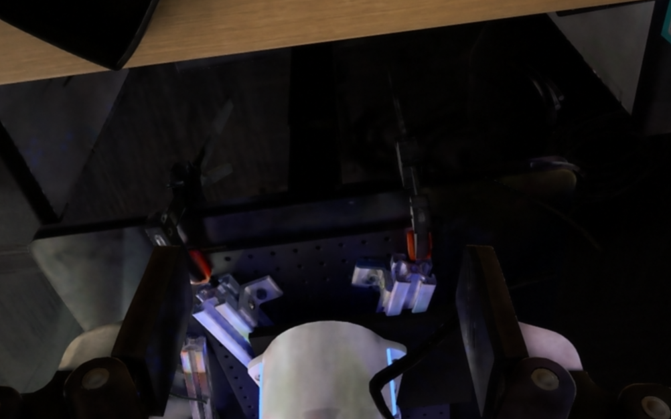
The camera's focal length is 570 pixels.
**Depth of the spot at pixel column 440, row 413 from the viewer in m? A rough figure will do. Just the number.**
0.9

**What's the depth to the spot at pixel column 669, row 199 in m? A rough figure will do. Just the number.**
1.6

**how far is it the spot at pixel column 427, row 49 to the spot at pixel column 582, row 183
(Unit: m) A rough figure will do. Just the number.**
0.6

**Please estimate how far the spot at pixel column 609, row 129 lies from the spot at pixel column 624, row 191. (Unit: m) A rough figure will do. Just the number.**
0.3

**How far does the spot at pixel column 427, row 49 lie from the point of view of this shot in m? A rough figure will do. Just the number.**
1.3

**closer to camera: the spot at pixel column 582, row 183 or the spot at pixel column 405, row 191?**
spot at pixel column 405, row 191

**Estimate depth: the spot at pixel column 624, row 191. (Unit: m) A rough figure will do. Just the number.**
1.6

**Distance of the spot at pixel column 609, row 129 from the lens in m? A rough figure will do. Just the number.**
1.4

